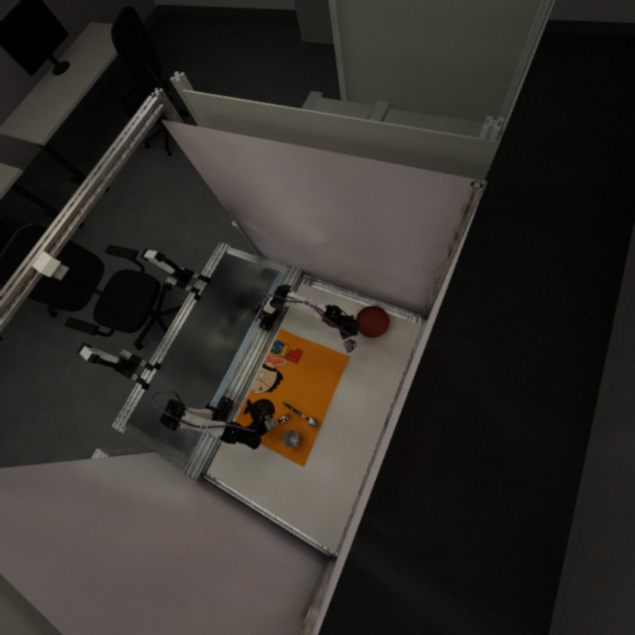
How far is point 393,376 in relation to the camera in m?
1.542

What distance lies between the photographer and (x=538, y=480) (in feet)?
6.267

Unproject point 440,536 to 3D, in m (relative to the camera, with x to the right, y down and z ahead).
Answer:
(0.746, 1.333, 1.913)

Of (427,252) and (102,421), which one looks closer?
(427,252)

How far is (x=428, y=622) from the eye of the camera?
1.791 m

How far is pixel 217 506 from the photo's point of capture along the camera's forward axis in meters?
1.404

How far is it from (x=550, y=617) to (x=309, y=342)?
77.97 inches

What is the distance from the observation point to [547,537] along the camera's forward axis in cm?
181.4

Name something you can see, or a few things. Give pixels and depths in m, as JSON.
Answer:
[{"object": "orange-red plate", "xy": [369, 327], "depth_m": 1.644}, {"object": "orange cloth", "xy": [318, 375], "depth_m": 1.612}]

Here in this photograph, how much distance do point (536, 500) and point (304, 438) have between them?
1509 millimetres

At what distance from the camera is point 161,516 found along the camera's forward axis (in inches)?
44.74

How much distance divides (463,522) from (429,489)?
9.86 inches

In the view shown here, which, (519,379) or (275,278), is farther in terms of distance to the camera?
(519,379)

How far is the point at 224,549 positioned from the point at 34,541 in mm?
567

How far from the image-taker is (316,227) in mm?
1319

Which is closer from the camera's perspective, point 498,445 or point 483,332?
point 498,445

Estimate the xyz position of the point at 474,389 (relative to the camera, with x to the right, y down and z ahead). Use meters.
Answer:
(1.075, 0.492, 2.146)

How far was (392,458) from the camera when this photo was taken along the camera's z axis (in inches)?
82.78
